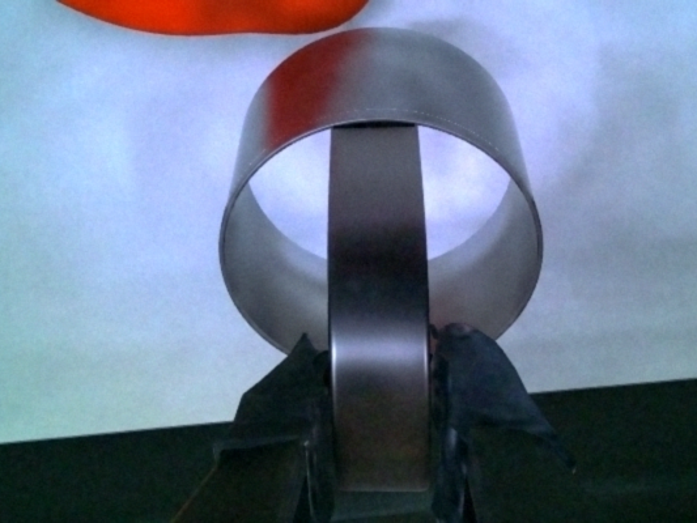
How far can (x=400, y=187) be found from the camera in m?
0.143

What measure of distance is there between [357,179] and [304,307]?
0.187ft

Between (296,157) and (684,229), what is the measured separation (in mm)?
105

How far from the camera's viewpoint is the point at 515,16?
0.229m

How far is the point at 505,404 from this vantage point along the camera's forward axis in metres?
0.131

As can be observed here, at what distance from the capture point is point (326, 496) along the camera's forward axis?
14.3cm

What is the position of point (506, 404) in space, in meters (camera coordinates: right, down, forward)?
(0.021, 0.019, 0.131)

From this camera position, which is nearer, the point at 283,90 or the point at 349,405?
the point at 349,405

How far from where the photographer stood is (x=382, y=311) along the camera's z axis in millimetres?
133

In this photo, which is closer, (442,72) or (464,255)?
(442,72)

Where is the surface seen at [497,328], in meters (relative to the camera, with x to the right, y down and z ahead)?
(0.027, 0.012, 0.182)

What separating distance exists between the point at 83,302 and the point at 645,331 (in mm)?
160

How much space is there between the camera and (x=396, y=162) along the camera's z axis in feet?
0.485

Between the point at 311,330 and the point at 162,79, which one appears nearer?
the point at 311,330

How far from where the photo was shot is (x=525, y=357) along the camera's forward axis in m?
0.293

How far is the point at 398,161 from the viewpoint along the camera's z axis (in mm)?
148

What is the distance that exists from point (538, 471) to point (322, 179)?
147 mm
